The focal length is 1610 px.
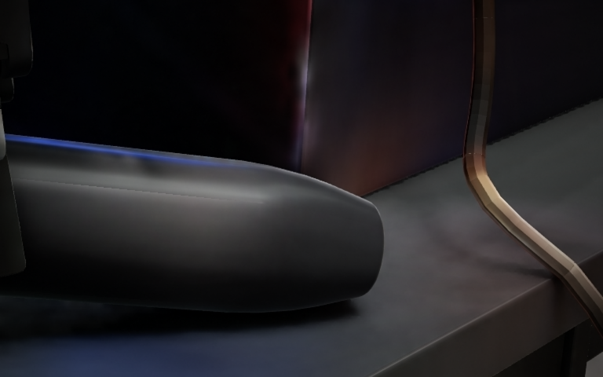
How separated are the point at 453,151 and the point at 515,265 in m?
0.099

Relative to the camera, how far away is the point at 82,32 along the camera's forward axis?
515 millimetres

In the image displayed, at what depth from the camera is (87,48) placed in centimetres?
51.6

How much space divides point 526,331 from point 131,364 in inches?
4.79

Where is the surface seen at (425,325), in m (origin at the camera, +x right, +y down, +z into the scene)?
(0.032, 0.035, 0.416)

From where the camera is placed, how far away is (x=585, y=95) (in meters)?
0.637

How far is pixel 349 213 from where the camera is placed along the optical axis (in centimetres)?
40.8

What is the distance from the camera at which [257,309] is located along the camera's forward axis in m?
0.406

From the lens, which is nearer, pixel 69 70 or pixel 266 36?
pixel 266 36

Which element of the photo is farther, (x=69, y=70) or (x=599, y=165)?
(x=599, y=165)

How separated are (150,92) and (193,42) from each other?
0.025 metres

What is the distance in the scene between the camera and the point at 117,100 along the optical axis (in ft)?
1.685

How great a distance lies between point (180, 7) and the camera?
49.0 cm

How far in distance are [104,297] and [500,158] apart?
8.33 inches

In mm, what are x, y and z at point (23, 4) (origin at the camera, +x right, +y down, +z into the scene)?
(-58, -38, 335)

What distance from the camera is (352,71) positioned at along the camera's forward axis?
0.488m

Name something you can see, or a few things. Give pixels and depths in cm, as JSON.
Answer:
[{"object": "black cylinder", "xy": [84, 221], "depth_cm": 37.7}]
